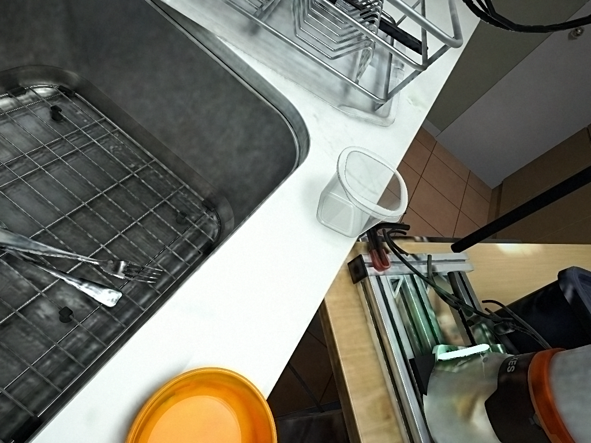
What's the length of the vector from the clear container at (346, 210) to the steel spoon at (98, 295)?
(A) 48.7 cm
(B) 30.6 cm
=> (B) 30.6 cm
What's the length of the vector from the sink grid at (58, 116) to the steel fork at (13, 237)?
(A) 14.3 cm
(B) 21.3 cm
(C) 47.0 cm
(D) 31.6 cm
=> (B) 21.3 cm
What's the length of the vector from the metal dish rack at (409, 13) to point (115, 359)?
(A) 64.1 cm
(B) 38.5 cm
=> (B) 38.5 cm
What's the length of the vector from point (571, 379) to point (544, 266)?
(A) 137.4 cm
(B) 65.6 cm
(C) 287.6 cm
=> (B) 65.6 cm
